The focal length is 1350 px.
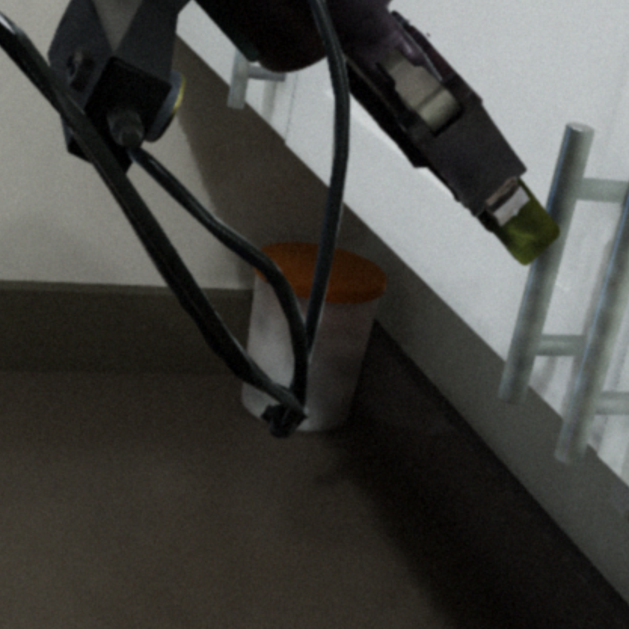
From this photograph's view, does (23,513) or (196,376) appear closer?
(23,513)

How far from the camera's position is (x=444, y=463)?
1418 mm

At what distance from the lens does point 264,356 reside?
153.8 centimetres

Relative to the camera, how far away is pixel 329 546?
133.6 centimetres

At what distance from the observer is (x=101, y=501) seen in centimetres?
134.4

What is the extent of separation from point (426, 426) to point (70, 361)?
1.414 feet

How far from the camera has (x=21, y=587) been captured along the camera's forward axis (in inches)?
46.84

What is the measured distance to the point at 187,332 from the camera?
162.6 centimetres

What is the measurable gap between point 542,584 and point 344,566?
0.198m

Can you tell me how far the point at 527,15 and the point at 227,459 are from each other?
34.22 inches

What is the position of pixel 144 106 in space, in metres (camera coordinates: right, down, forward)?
(-0.054, -0.067, 0.438)

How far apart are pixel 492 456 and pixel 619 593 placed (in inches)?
9.55

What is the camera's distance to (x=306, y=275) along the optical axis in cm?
151.2

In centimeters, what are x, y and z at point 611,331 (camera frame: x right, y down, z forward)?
(11.8, 0.7, 52.9)

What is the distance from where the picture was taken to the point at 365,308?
1.518 meters

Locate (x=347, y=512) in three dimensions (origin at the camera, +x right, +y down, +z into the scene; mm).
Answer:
(35, 207, 1405)

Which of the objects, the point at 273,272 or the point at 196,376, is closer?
the point at 273,272

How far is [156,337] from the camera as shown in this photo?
5.298 feet

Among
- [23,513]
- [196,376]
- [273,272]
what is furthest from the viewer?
[196,376]

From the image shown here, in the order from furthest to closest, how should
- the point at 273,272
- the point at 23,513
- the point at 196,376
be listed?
1. the point at 196,376
2. the point at 23,513
3. the point at 273,272

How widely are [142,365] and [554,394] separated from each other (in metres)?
1.045

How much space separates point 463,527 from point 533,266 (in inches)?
32.76
